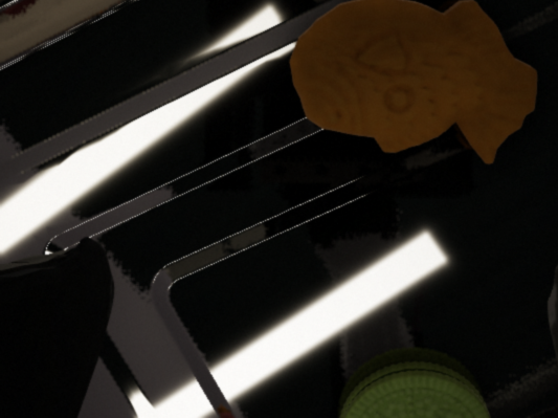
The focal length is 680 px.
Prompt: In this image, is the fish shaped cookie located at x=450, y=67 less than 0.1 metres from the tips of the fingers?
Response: Yes.

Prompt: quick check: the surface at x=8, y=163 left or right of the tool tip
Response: With respect to the fingers, the surface at x=8, y=163 is located on the left.

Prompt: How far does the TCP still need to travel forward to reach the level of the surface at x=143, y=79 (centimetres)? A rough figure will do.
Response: Projected onto the approach axis, the distance from the fingertips to the surface at x=143, y=79 comes to 8 centimetres.

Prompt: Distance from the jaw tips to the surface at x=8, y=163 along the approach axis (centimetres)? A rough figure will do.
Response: The forward distance from the fingertips along the gripper's axis to the surface at x=8, y=163 is 7 centimetres.

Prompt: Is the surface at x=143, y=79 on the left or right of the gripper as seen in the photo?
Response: For alignment with the surface at x=143, y=79, the direction of travel is left.

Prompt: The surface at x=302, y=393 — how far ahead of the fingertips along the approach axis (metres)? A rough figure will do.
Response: For the fingertips to be even with the surface at x=302, y=393, the arm must advance 0.03 metres.

